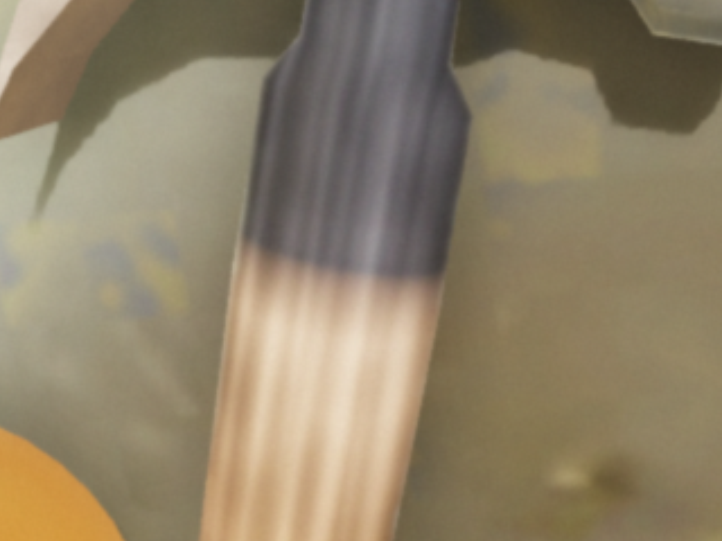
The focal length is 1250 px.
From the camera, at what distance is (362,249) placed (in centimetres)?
15.8

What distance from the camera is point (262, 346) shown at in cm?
16.5

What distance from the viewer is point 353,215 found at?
0.157m

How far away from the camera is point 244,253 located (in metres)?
0.166

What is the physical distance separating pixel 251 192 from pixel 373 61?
0.079 ft

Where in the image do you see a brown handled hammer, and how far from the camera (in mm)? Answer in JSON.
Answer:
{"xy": [391, 172], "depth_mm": 155}

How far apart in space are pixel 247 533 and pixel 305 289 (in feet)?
0.121

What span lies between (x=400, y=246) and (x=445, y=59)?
0.024 meters

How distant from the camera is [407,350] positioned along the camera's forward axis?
0.540 ft

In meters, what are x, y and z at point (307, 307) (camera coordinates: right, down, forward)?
(-0.007, 0.005, 0.161)

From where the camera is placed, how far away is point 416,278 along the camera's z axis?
0.529ft

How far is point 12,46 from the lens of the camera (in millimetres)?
161

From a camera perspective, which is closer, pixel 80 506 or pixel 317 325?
pixel 317 325

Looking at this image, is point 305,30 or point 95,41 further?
point 95,41

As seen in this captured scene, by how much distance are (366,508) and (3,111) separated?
7.1 centimetres

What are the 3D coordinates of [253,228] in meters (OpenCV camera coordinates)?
(-0.014, -0.005, 0.164)

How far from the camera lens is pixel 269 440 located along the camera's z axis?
168mm
